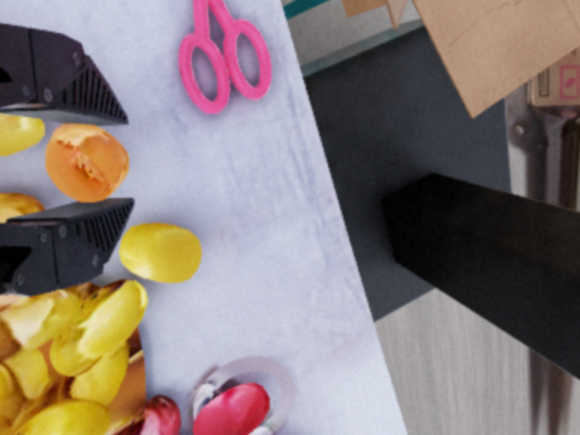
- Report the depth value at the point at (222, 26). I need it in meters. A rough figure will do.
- roughly 0.22 meters
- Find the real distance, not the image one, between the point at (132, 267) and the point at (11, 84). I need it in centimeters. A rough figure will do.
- roughly 14 centimeters
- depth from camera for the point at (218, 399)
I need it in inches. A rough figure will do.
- roughly 12 inches
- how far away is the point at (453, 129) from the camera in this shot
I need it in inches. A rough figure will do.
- roughly 33 inches
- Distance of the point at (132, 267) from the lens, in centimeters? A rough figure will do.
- roughly 22 centimeters
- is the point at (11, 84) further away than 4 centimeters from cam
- yes
